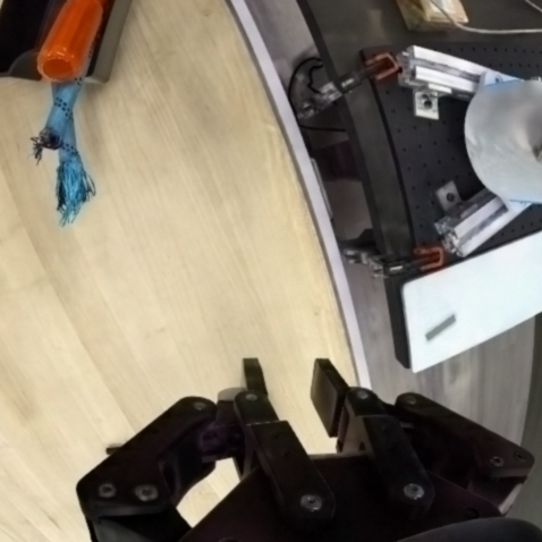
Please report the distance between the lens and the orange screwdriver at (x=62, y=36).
15.3 centimeters.
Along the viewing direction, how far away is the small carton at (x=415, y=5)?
35.8 centimeters.
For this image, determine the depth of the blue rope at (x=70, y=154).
20.2 centimeters.
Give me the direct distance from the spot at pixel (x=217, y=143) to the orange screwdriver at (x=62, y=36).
14.8 centimeters.
